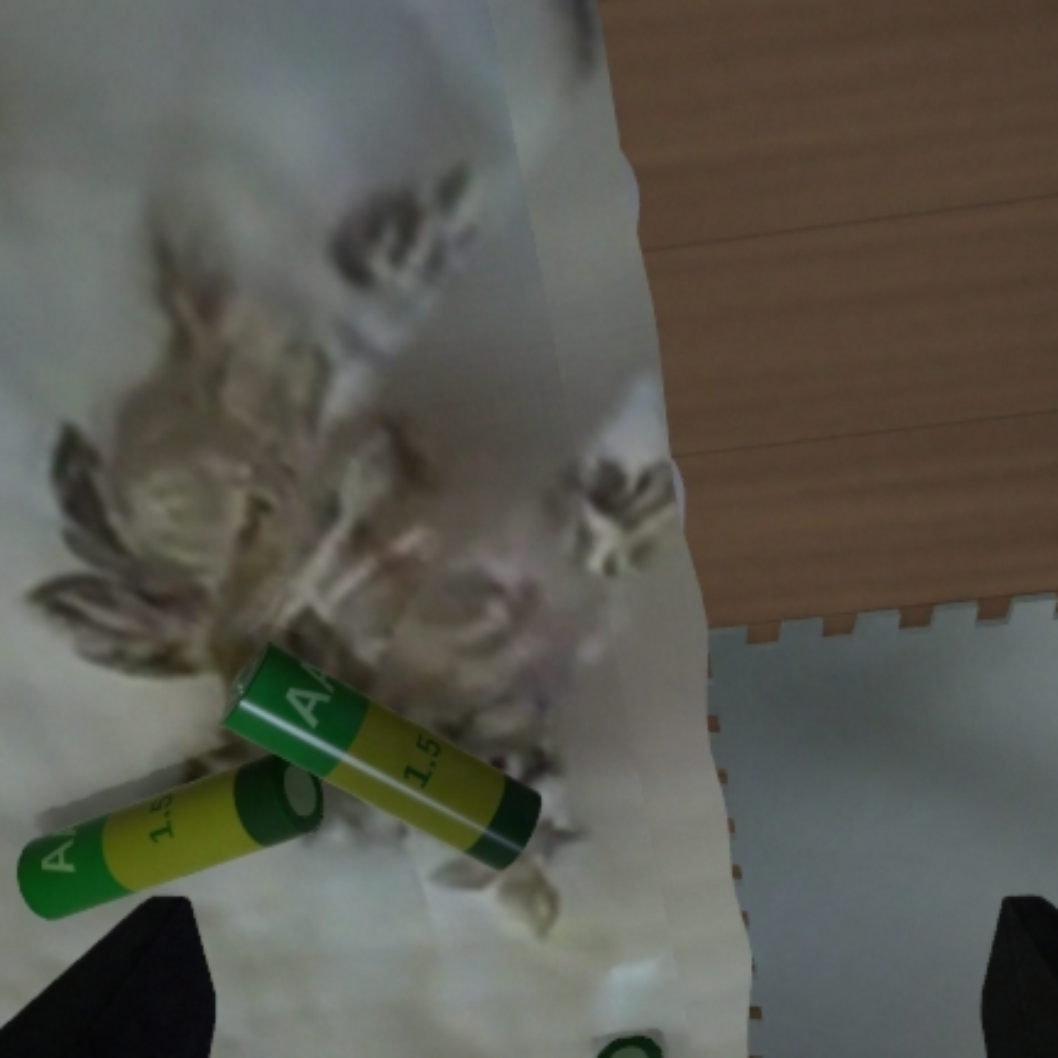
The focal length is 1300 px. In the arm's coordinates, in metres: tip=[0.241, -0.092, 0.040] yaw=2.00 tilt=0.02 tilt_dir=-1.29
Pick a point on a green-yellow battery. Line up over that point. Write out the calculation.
Green-yellow battery: at (402, 787)
Spot straight below the gripper: (623, 432)
Gap right in the picture ≈ -0.034 m
Gap up in the picture ≈ -0.053 m
Picture right, in the arm's axes = (cos(yaw), sin(yaw)) = (cos(2.00), sin(2.00)) = (-0.416, 0.909)
Picture up, in the arm's axes = (-sin(yaw), cos(yaw)) = (-0.909, -0.416)
Move = gap right × picture right + gap up × picture up = -0.034 × (-0.416, 0.909) + (-0.053) × (-0.909, -0.416) = (0.062, -0.009) m
Target = tip + move = (0.241, -0.092) + (0.062, -0.009) = (0.303, -0.101) m
Distance to move = √(0.062² + (-0.009)²) = 0.063 m
Lined up before the move (within 0.02 m)? 0.063 ≥ 0.02, so no
